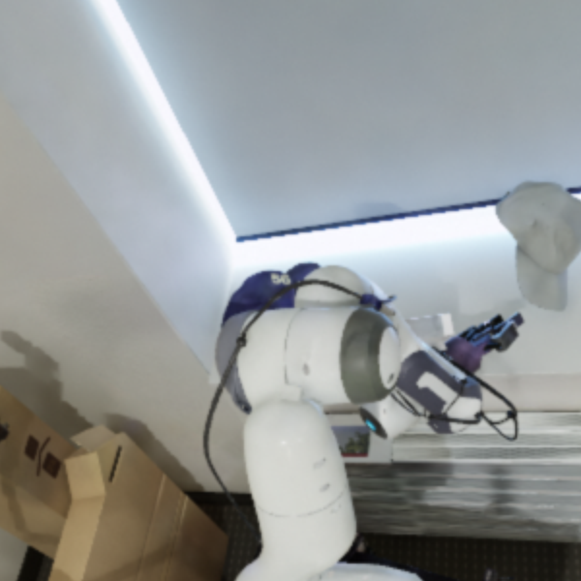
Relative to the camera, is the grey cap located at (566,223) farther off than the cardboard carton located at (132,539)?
Nope
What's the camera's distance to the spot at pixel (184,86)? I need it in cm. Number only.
149
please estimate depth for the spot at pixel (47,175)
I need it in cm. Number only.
118
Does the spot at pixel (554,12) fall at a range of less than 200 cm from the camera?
Yep
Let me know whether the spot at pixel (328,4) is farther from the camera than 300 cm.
Nope
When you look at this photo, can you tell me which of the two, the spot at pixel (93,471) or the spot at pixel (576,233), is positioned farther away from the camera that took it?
spot at pixel (93,471)
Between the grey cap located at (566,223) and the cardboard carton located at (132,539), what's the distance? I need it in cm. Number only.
118
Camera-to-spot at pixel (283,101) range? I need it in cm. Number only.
150
